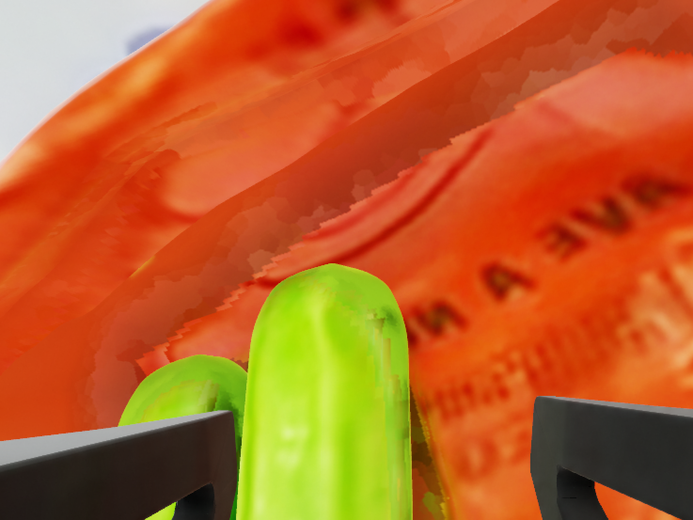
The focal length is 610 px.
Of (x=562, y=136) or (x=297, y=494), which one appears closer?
(x=297, y=494)

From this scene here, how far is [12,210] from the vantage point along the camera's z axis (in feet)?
0.40

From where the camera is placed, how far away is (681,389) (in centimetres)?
14.1

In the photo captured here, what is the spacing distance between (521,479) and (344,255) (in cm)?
9.3

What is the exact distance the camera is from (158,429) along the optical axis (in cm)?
7.2

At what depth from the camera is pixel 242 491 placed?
14.5cm

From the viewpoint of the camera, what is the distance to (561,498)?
0.285 feet

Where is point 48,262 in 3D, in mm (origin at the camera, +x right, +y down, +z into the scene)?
(-67, 1, 141)

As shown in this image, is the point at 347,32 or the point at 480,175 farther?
the point at 480,175

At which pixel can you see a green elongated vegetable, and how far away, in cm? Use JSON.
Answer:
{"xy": [332, 398], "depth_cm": 14.4}

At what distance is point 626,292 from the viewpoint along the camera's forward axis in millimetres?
157

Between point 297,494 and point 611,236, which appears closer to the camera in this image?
point 297,494

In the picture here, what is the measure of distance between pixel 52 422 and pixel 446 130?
15.5 cm

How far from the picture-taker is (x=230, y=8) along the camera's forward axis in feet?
0.36

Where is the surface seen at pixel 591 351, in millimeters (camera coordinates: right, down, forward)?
(65, 24, 156)

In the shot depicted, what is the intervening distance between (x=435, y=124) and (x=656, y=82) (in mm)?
64

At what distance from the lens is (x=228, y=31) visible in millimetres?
110

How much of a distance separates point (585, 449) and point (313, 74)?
8.7cm
